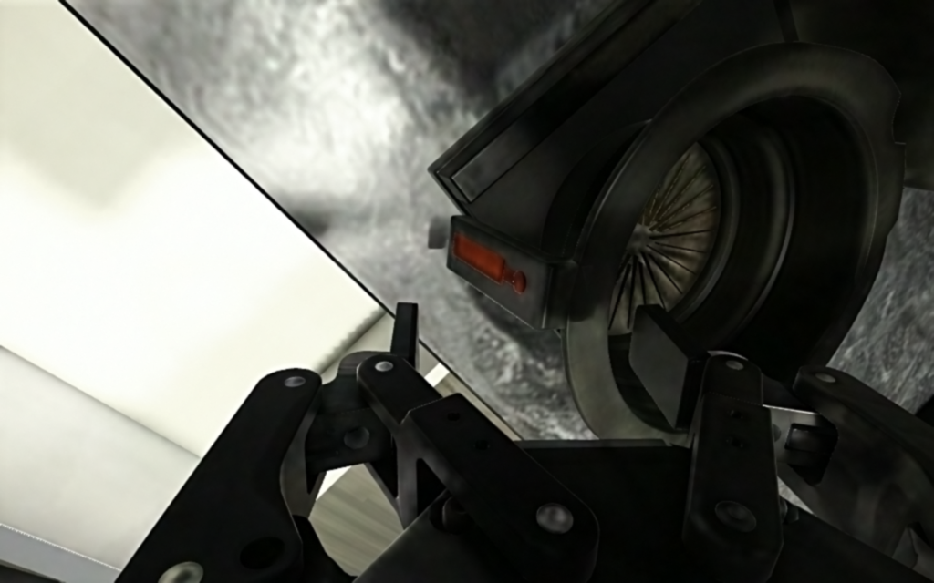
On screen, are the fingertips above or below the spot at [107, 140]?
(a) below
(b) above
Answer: a
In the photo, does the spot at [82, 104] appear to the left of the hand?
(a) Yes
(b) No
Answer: a
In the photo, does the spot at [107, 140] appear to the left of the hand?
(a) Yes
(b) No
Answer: a
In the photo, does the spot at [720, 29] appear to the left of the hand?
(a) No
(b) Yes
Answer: a
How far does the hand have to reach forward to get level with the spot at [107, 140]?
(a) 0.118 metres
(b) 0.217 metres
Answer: b
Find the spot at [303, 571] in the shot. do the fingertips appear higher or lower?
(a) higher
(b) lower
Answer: a
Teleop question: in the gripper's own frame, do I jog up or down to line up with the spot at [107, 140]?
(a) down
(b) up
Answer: b
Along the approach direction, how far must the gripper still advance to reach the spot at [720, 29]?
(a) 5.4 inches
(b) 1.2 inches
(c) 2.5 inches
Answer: a
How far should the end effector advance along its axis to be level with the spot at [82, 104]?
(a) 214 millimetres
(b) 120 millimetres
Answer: a
